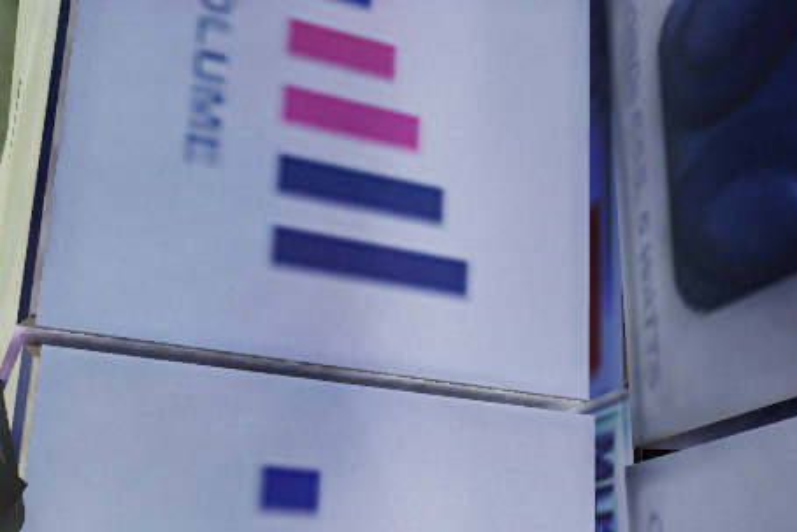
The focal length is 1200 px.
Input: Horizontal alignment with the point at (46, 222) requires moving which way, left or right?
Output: left
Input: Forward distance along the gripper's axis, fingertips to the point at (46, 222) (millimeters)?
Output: 98 millimetres
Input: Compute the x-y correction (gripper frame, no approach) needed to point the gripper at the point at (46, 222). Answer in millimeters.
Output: left by 75 millimetres, down by 25 millimetres
